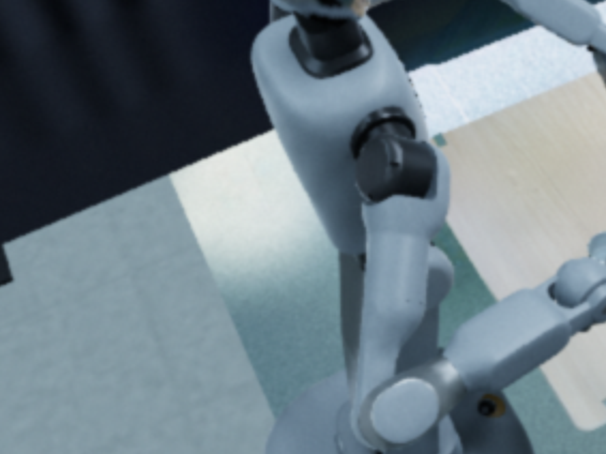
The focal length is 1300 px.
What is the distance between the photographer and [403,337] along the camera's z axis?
5.915 feet

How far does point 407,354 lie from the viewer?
92.72 inches

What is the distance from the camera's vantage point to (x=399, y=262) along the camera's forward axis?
5.901 ft

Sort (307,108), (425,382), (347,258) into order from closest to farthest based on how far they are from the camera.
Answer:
(425,382) → (307,108) → (347,258)

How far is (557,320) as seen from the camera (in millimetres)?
1822

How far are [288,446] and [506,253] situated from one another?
669 mm

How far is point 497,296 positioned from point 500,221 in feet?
0.624

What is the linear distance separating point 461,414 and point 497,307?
3.096 feet

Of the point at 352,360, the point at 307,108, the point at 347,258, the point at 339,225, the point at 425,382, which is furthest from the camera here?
the point at 352,360

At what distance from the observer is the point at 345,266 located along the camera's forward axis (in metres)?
2.349

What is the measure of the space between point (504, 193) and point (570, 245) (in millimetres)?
197

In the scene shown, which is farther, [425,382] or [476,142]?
[476,142]

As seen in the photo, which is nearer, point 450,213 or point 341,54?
point 341,54

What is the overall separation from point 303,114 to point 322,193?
0.593 ft

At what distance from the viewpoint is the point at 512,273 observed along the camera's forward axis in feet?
8.138

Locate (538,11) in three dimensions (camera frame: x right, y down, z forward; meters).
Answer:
(0.413, -0.379, 2.265)

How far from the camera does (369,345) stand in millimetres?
1803

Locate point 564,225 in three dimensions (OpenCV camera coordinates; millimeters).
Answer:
(515, -3, 2530)

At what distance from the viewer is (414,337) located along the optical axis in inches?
91.65

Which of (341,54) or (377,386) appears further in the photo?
(341,54)

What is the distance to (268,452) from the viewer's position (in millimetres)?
2829

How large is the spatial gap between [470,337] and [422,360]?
565mm

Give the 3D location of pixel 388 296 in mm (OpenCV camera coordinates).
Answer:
(118, 96, 1791)
